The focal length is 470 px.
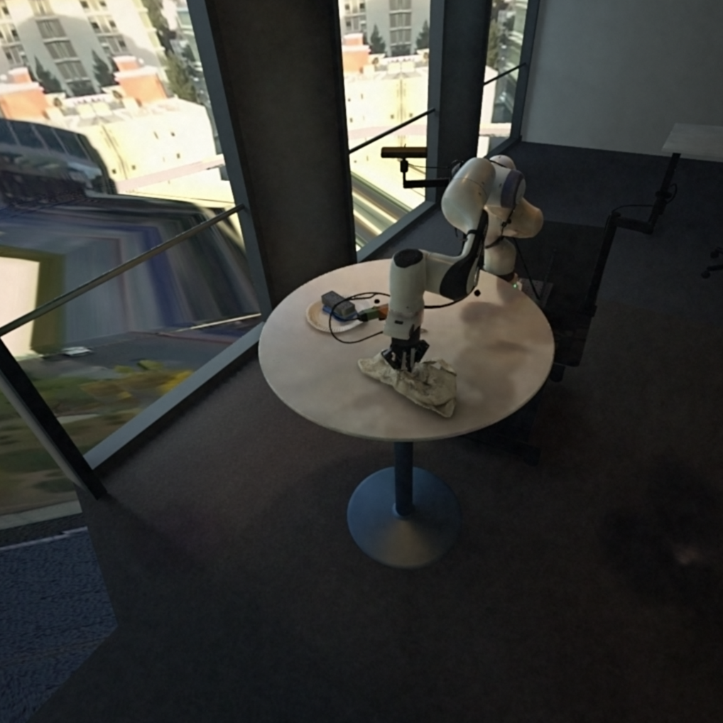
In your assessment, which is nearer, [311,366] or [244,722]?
[311,366]

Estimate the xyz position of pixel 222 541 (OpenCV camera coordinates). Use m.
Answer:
(-0.639, 0.829, 2.144)

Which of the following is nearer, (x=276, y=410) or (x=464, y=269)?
(x=464, y=269)

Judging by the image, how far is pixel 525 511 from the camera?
7.118ft

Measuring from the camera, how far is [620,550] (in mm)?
2005

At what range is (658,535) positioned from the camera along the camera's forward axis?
6.705ft

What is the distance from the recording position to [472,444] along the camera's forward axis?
8.155 feet

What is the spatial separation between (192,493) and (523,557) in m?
1.603

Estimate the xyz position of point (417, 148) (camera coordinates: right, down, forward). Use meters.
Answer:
(0.206, -0.787, 1.715)

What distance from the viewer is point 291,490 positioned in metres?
2.334

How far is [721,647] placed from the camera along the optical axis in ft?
5.604

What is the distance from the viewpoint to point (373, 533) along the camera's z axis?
211.7cm

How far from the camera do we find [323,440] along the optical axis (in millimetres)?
2569

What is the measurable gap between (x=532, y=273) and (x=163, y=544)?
2.080 metres

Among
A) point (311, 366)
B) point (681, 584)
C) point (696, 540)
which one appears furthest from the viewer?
point (696, 540)

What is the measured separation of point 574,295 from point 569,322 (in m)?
0.199

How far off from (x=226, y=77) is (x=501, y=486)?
2455mm
